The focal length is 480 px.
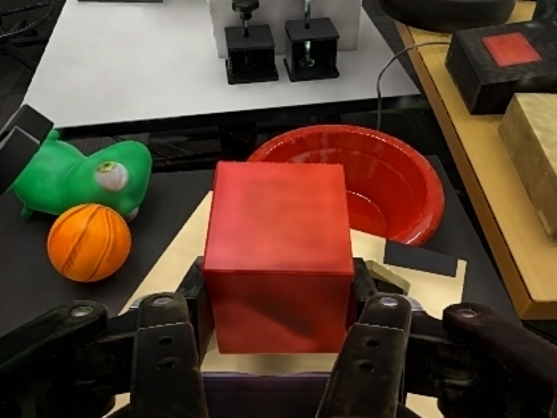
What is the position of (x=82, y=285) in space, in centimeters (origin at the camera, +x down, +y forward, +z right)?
(6.3, 40.3, -16.1)

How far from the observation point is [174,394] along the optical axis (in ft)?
0.259

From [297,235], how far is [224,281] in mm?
27

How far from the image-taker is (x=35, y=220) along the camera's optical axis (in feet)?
1.501

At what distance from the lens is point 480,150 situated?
1.555ft

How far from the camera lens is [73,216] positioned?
374mm

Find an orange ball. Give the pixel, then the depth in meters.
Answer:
[76, 244], 0.365 meters

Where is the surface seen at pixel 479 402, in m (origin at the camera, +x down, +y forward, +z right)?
(0.048, 0.118, 0.050)

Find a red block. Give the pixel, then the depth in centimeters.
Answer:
[280,295], 15.0 centimeters

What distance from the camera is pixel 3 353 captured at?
0.330ft

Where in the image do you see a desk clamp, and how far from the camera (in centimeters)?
[308, 37], 76.5 centimeters

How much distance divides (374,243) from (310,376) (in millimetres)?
152

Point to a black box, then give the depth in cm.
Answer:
[480,52], 52.8 cm

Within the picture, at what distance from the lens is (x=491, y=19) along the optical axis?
64.5 centimetres

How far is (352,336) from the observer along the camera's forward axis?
9.8cm

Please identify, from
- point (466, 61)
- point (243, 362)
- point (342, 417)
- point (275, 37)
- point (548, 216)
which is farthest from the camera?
point (275, 37)

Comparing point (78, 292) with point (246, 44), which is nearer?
point (78, 292)

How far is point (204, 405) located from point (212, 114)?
0.710 metres

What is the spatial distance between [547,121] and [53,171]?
0.449 meters

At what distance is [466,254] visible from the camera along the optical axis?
417mm
